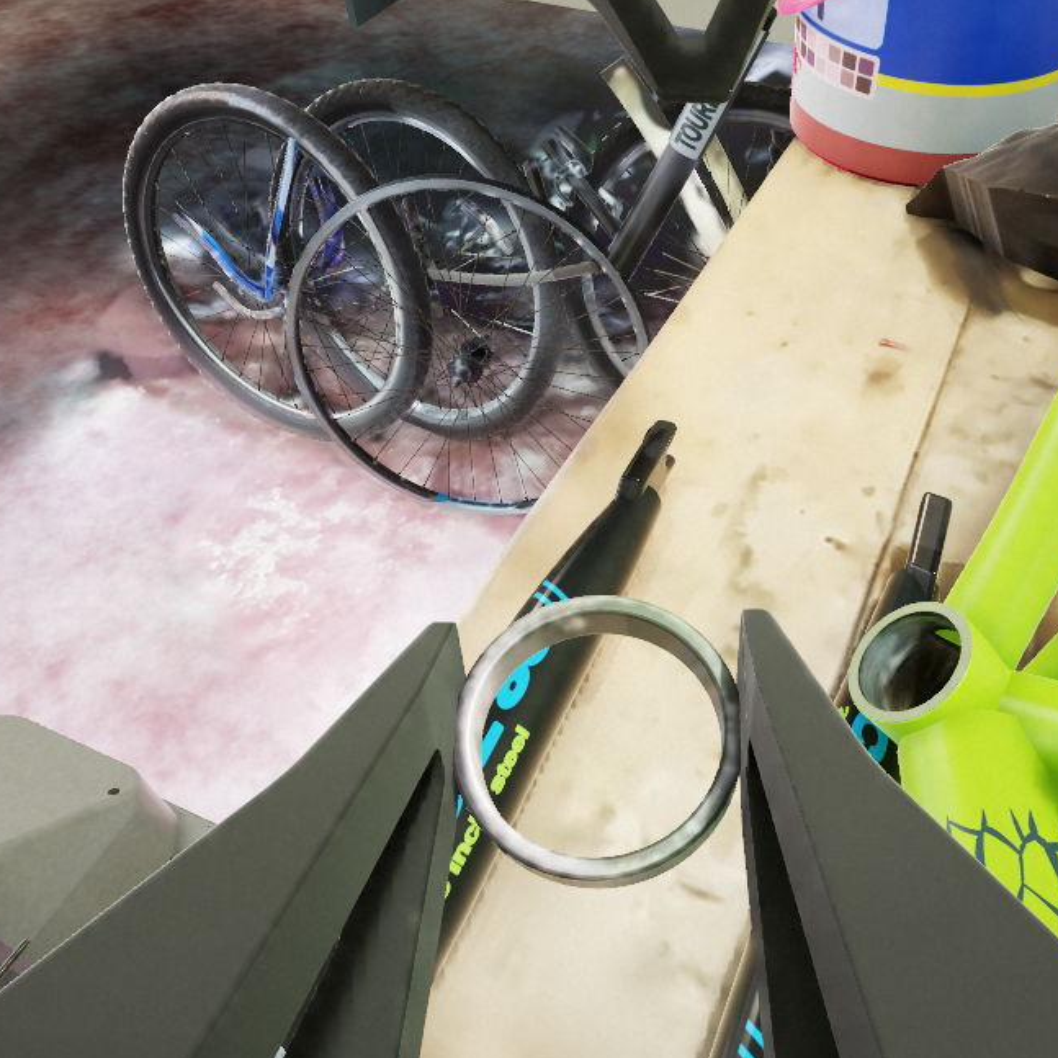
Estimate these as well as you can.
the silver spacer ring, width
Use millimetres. Something like 33 mm.
